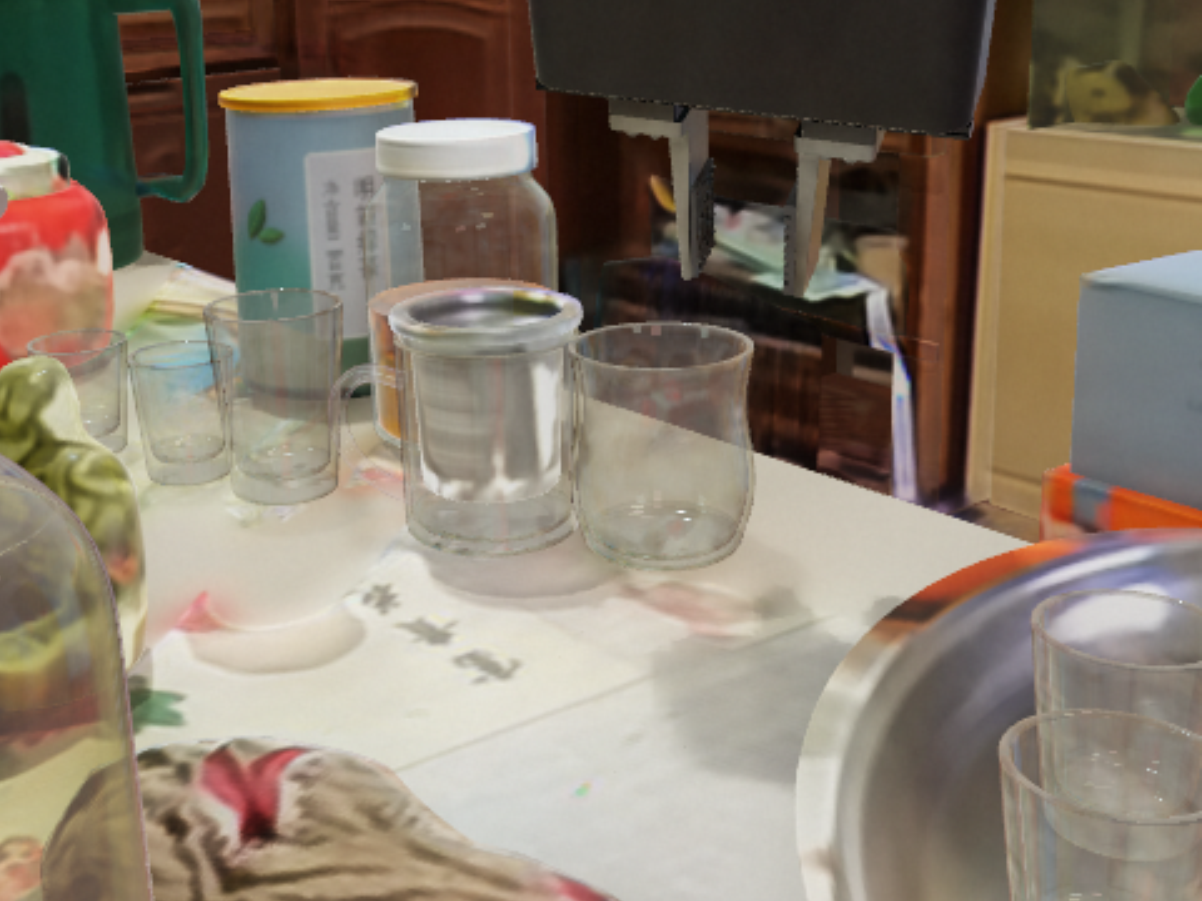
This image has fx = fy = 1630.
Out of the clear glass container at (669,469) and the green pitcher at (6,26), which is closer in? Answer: The clear glass container
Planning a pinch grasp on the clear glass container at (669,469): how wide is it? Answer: Roughly 6.7 centimeters
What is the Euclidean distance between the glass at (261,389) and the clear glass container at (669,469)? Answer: Roughly 18.1 centimeters
